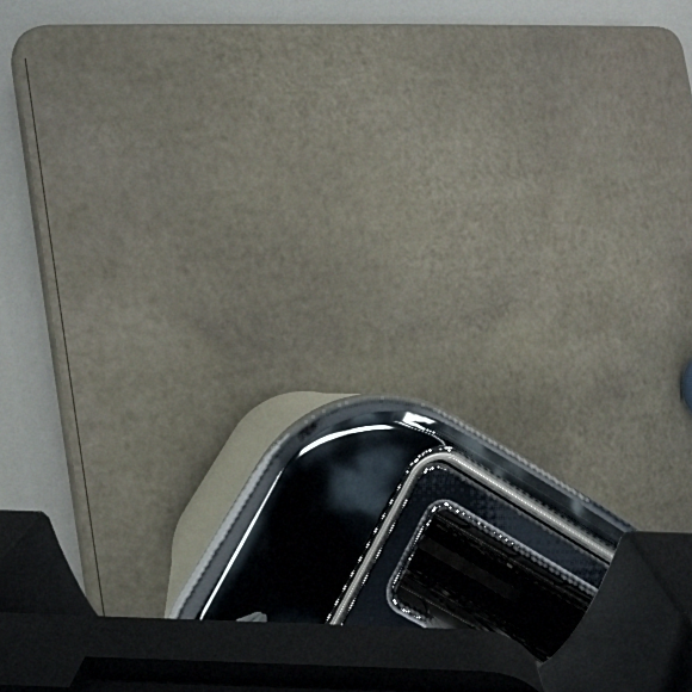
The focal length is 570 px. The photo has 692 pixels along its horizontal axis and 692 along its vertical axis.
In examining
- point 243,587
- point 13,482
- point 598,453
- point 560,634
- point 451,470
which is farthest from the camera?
point 598,453

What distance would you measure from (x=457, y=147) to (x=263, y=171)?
0.142 metres

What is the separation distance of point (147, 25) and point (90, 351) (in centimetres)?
20.7

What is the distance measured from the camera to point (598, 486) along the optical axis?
1.373ft

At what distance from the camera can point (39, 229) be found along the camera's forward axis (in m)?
0.335

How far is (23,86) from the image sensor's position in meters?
0.338

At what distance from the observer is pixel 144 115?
1.161ft

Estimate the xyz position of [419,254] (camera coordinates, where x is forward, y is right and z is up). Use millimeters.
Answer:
(395, 51, 63)

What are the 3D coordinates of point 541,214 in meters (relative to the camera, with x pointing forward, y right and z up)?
(0.422, 0.146, 0.098)

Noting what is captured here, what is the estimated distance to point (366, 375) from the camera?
1.243ft

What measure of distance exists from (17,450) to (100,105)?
0.219 metres

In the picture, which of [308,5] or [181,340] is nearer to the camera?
[181,340]

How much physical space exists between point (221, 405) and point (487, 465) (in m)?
0.196

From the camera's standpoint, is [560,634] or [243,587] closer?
[243,587]

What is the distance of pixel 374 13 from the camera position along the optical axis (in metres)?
0.449

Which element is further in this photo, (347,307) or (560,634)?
(347,307)

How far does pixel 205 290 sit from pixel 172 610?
209 millimetres

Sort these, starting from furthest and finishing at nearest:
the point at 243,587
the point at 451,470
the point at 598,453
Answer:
the point at 598,453
the point at 451,470
the point at 243,587

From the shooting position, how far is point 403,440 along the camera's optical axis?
19.8 cm

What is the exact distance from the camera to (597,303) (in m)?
0.430

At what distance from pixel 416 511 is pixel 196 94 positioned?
29.7cm

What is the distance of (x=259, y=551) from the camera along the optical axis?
0.604ft

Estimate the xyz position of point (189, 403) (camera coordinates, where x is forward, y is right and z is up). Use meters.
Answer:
(0.349, -0.095, -0.035)
